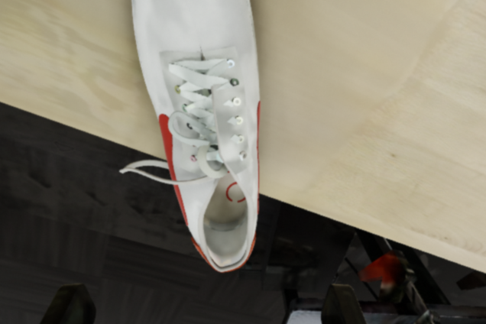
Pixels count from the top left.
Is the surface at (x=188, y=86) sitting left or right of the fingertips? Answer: Left.
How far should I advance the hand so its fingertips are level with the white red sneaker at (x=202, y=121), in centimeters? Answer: Approx. 10.2cm.
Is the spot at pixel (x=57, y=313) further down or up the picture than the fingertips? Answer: Down.
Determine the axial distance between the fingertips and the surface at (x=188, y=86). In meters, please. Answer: Approx. 0.111m.
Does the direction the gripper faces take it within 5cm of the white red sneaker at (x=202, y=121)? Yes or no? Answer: Yes.
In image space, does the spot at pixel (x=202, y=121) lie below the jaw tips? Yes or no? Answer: No.
